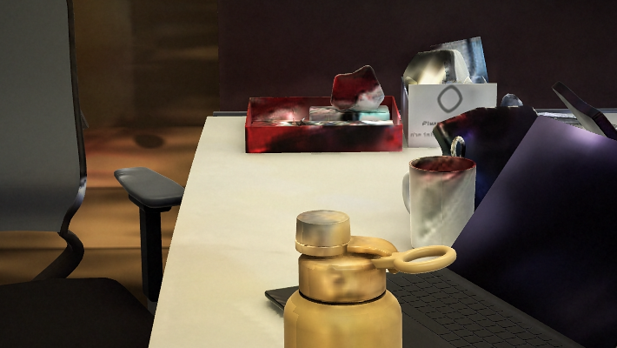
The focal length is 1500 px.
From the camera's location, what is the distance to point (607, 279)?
1.560m

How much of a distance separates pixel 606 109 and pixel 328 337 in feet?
5.660

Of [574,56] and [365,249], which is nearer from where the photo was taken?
[365,249]

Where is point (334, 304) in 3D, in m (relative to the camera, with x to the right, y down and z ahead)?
(0.019, 0.095, 1.094)

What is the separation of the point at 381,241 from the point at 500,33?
5.331ft

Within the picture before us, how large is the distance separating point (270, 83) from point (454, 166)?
83.3 centimetres

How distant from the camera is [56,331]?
237.2 centimetres

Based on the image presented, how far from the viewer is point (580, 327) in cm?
155.3

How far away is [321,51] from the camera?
2699mm

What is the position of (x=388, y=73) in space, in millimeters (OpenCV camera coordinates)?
(143, -181, 2708)

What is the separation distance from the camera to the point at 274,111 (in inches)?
104.84

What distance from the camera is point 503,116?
6.815 feet

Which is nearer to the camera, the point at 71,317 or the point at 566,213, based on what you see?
the point at 566,213

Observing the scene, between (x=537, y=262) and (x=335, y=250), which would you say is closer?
(x=335, y=250)

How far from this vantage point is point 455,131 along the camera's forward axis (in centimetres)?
202.8

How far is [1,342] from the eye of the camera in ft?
7.637

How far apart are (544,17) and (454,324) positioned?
119.9cm

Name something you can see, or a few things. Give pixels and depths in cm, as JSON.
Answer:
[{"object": "black tablet", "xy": [591, 118], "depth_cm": 180.8}, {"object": "pale flat block", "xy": [367, 116], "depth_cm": 257.6}]
